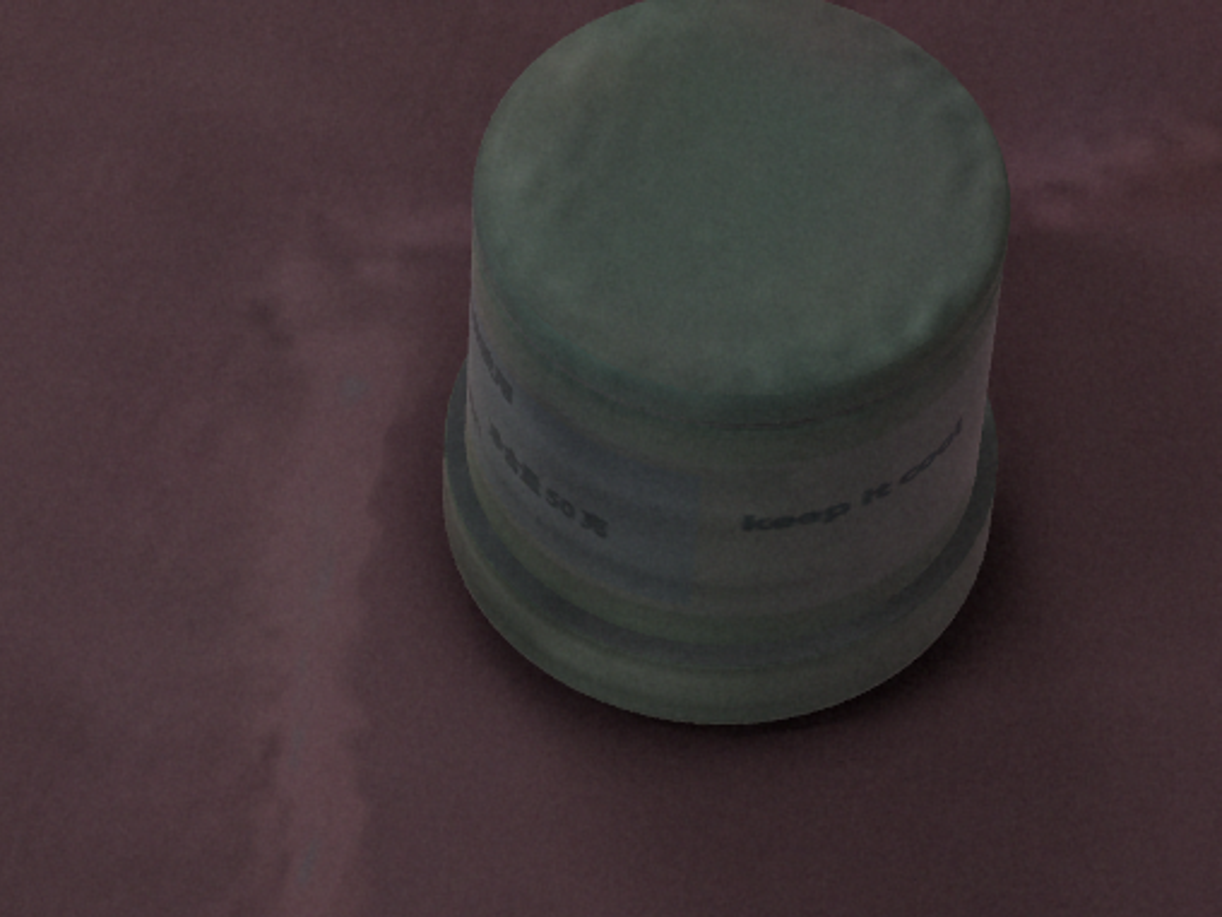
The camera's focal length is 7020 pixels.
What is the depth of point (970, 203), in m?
0.644
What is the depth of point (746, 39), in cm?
65.6
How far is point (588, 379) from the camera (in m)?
0.636
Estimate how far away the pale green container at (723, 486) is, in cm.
67.6
